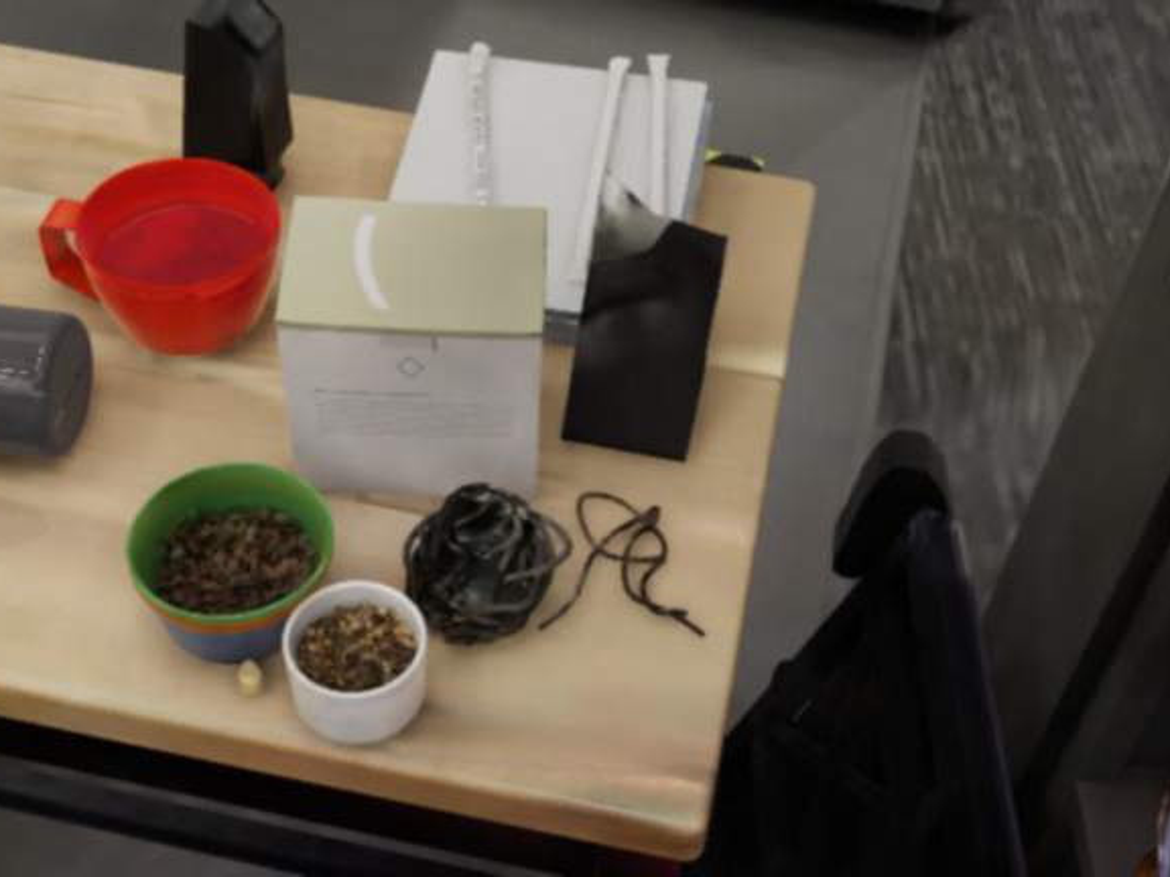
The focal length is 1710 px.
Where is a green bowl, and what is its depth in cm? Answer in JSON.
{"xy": [267, 488], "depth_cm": 104.6}
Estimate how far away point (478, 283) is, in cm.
102.2
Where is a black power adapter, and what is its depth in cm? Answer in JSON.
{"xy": [476, 543], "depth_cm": 102.2}
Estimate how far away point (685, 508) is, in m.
1.113
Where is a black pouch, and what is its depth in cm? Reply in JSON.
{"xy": [630, 360], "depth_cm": 113.2}
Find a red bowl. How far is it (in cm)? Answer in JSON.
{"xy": [153, 228], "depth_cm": 121.1}
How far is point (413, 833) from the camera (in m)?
1.060
